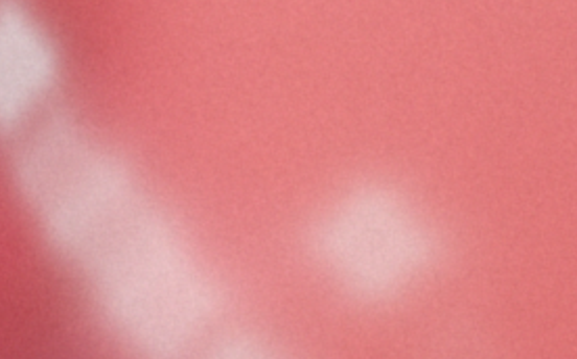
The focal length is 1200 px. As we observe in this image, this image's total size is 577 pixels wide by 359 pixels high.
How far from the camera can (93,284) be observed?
0.027m

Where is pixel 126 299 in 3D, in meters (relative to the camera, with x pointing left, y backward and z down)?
(0.004, -0.027, 0.003)

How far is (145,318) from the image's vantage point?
0.087 ft

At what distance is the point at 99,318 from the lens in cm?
2.6

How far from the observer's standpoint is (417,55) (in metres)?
0.031

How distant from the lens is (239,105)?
0.096ft

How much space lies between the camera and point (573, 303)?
28 millimetres

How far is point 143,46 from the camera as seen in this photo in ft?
0.098

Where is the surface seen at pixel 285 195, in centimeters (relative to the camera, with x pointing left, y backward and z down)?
(0.0, -2.8, 0.0)

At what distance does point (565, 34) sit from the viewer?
0.032 metres

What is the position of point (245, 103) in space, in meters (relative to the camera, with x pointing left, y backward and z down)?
(0.001, -0.029, -0.002)

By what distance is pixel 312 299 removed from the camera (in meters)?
0.027
